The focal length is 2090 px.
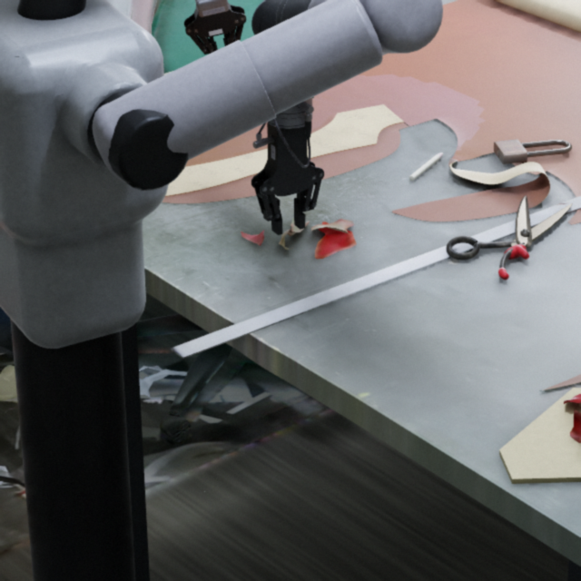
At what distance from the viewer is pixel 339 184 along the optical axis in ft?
9.229

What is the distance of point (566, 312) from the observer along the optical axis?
249.5 centimetres

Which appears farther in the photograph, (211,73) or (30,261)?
(30,261)

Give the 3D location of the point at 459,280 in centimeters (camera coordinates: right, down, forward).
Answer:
(20.8, -1.3, 257.1)

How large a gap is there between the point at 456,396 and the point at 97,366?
0.434m

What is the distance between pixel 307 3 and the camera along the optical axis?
2.330 m

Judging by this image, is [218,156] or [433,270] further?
[218,156]

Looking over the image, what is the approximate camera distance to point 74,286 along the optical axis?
7.762 ft

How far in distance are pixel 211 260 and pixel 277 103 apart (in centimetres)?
50.5

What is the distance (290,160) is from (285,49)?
0.428 meters

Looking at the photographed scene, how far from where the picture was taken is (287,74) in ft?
7.001

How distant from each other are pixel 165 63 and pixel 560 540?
7.457ft

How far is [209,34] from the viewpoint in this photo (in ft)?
9.963

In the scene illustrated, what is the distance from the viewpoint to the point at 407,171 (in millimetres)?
2849

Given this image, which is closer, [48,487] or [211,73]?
[211,73]

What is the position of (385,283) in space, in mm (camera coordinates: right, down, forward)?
(116, -8, 2564)

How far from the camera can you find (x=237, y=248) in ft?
8.700
